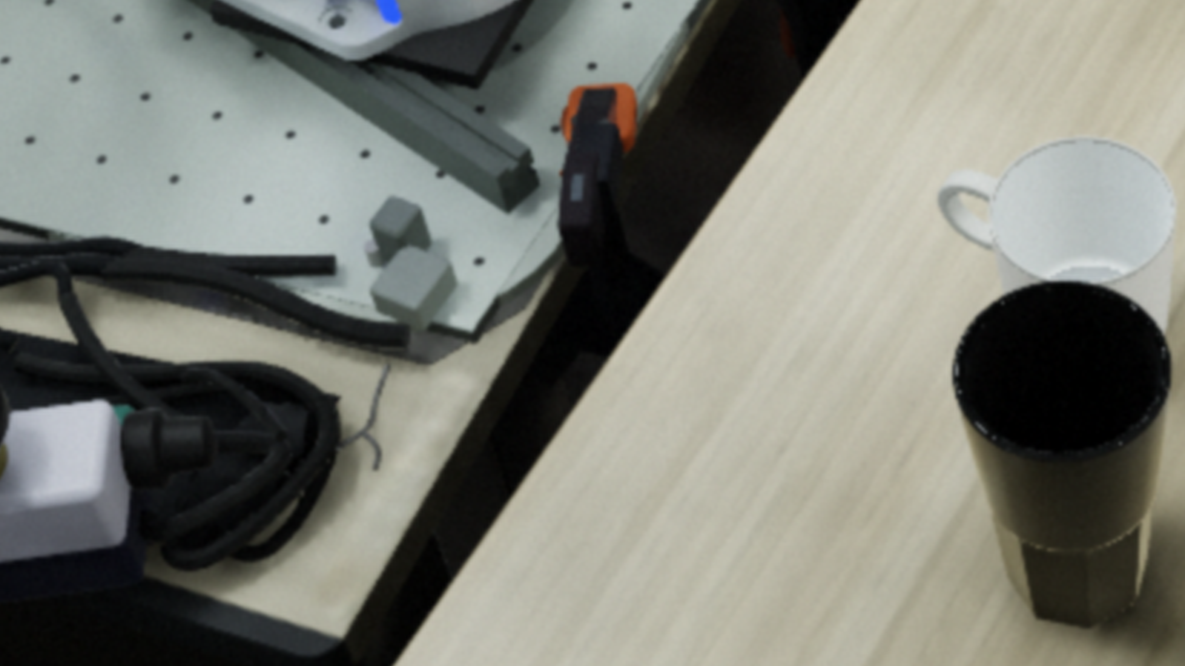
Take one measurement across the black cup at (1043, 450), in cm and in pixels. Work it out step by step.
True size ≈ 7.1 cm
Edge pixels: (967, 441), (1161, 464)
Apparent size = √((1161 - 967)² + (464 - 441)²) = 195 px
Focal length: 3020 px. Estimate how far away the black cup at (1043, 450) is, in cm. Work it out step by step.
Distance = focal length × true size / apparent size = 3020 × 7.1 / 195 = 110.0 cm
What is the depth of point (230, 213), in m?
1.426
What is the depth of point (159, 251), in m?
1.399
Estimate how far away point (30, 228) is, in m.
1.435
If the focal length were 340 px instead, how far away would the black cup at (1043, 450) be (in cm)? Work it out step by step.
Distance = focal length × true size / apparent size = 340 × 7.1 / 195 = 12.4 cm
